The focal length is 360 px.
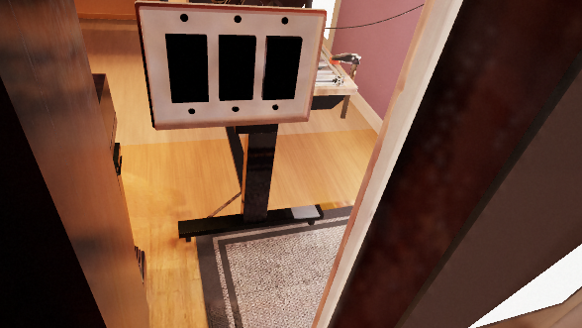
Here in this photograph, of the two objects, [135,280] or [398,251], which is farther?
[135,280]

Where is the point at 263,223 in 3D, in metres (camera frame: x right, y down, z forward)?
(-0.116, 0.253, 1.544)

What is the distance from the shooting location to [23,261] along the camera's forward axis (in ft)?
1.646

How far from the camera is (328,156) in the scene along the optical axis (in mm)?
2198

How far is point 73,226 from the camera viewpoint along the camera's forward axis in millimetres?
516

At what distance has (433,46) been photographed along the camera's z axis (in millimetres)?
428

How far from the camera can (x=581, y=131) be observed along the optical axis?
1.793ft

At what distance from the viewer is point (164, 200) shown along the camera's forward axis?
69.58 inches

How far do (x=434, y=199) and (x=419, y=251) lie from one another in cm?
8.1

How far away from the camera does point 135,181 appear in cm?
183.8

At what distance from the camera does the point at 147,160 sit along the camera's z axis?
6.472 feet

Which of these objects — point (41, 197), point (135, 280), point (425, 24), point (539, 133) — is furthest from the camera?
point (135, 280)

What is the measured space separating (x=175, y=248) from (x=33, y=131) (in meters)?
1.251

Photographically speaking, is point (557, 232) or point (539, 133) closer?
point (539, 133)

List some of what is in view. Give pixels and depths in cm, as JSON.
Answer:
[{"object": "switch plate", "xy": [193, 81], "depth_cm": 35.6}]

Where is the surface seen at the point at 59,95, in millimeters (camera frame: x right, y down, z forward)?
(-317, -93, 507)

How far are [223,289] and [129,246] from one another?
0.564 m

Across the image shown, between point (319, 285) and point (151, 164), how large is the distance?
1093mm
